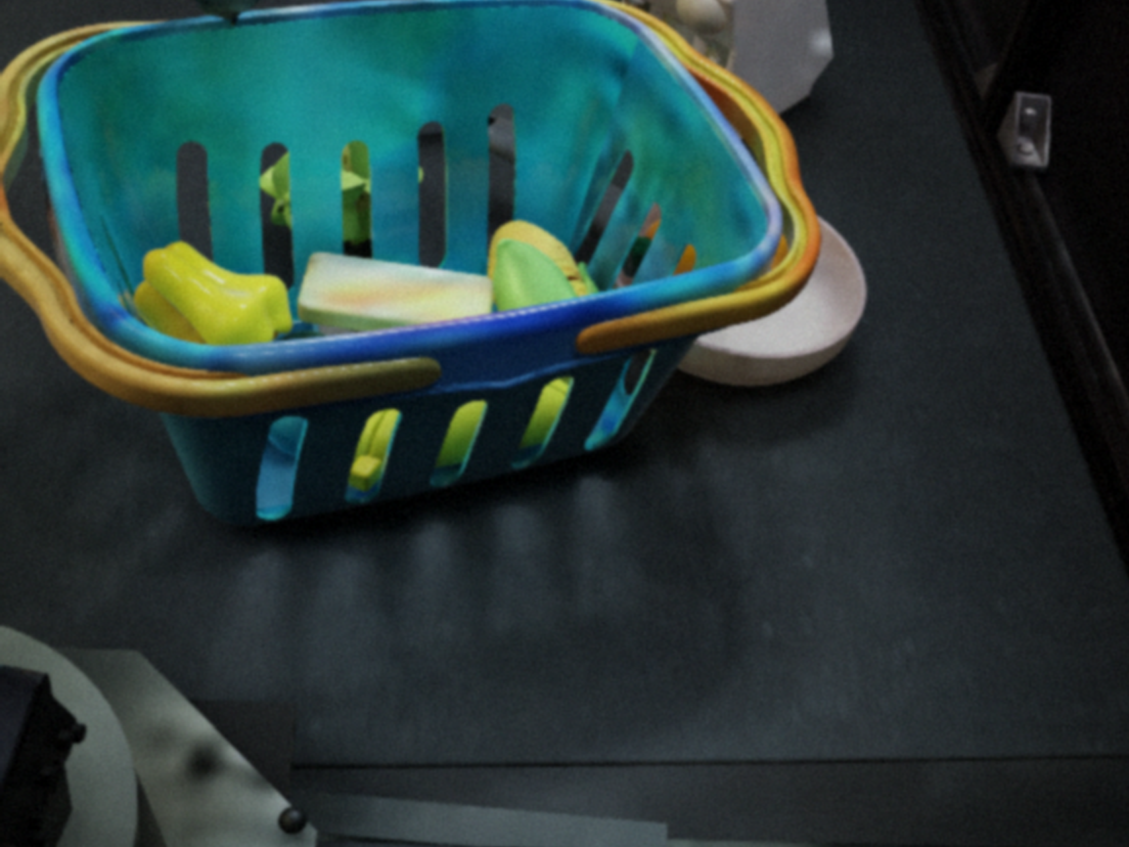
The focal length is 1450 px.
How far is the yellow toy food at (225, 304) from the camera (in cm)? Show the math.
True size ≈ 5.7 cm
Edges: (143, 273), (291, 329)
Size in the image = √((291 - 143)² + (329 - 273)²) = 158 px
Depth = focal length × true size / size in the image = 1450 × 5.7 / 158 = 52.3 cm
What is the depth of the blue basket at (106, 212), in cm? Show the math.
True size ≈ 26.9 cm
Edges: (15, 289), (815, 216)
Size in the image = √((815 - 15)² + (289 - 216)²) = 803 px
Depth = focal length × true size / size in the image = 1450 × 26.9 / 803 = 48.6 cm
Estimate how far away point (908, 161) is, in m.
0.780
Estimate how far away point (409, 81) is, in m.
0.585
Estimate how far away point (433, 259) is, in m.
0.658
